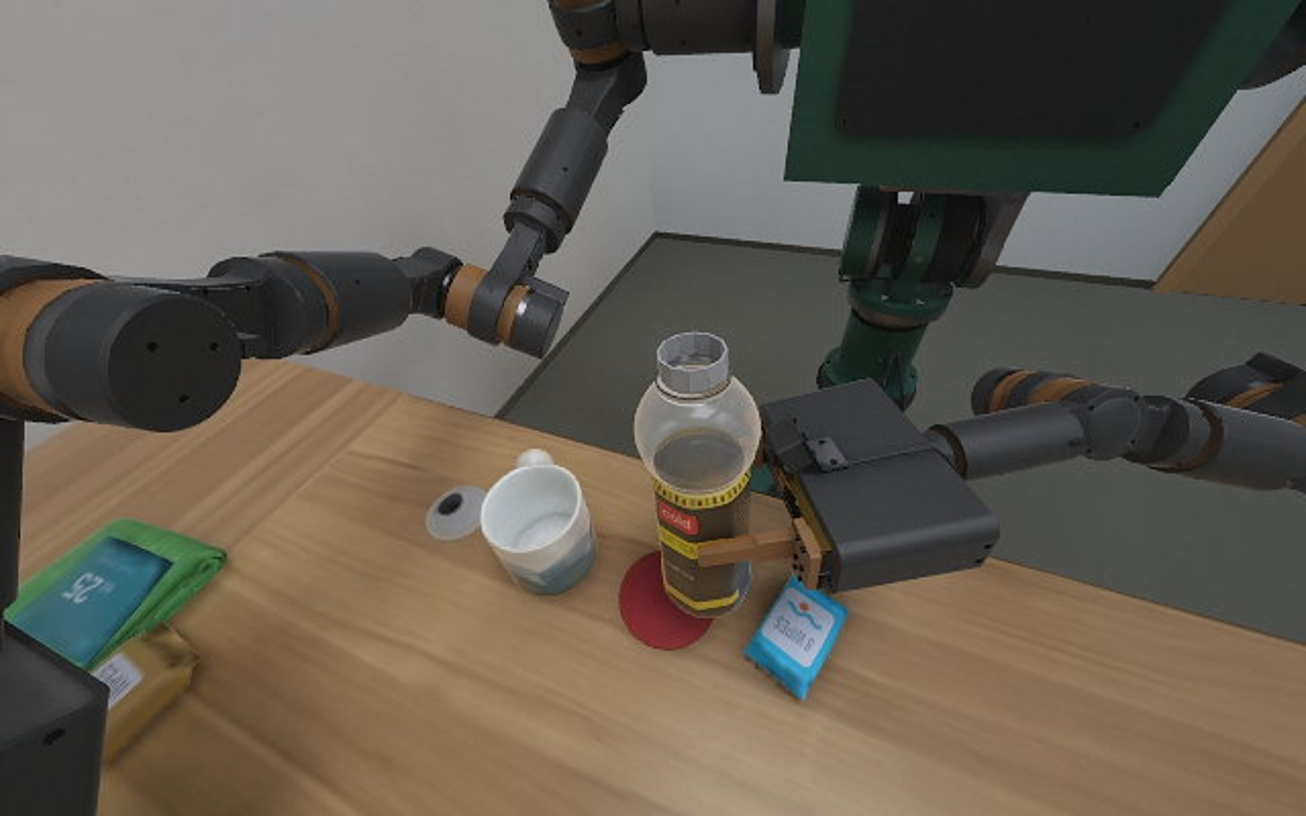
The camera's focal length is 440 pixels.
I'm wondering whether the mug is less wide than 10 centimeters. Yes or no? Yes.
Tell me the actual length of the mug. The longest measurement of the mug is around 12.5 centimeters.
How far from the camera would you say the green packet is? Seen from the camera, the green packet lies at a depth of 43.4 centimeters.
